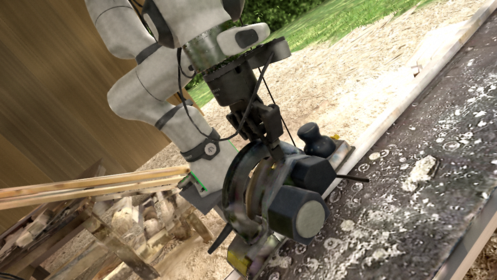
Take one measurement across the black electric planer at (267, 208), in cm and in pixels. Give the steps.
Physical size ≈ 29.1 cm
Endpoints: (230, 265), (319, 129)
Apparent size = sqrt((319 - 230)^2 + (265 - 129)^2) = 163 px
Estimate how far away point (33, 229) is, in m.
1.32
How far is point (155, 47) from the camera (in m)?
0.69
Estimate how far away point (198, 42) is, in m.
0.40
